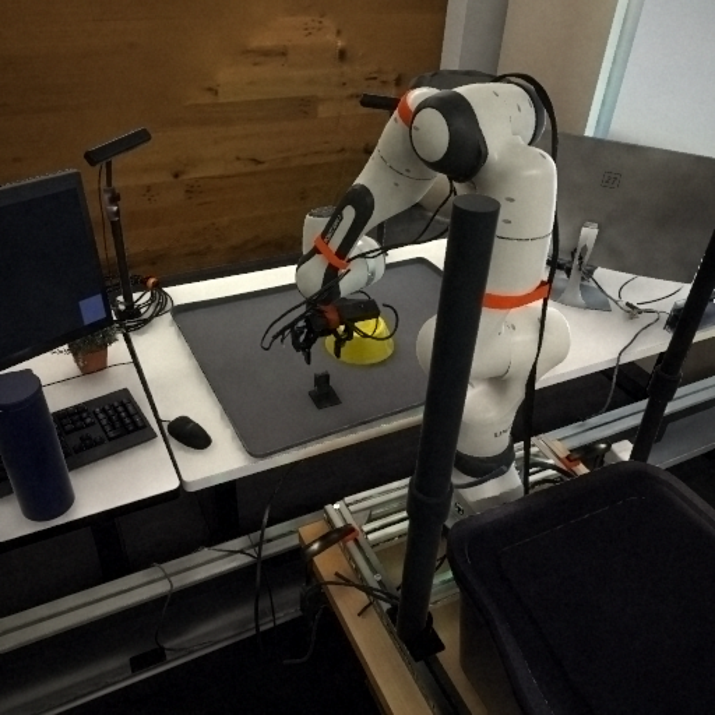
Question: What depth does the camera see the point at column 679, row 408 at?
Answer: ~6 ft

Question: What's the camera depth reading for the dark blue tumbler at column 41, row 478?
Answer: ~4 ft

Question: checking depth order, the point at column 535, row 574 or the black keyboard at column 83, row 446 nearer the camera?
Answer: The point at column 535, row 574

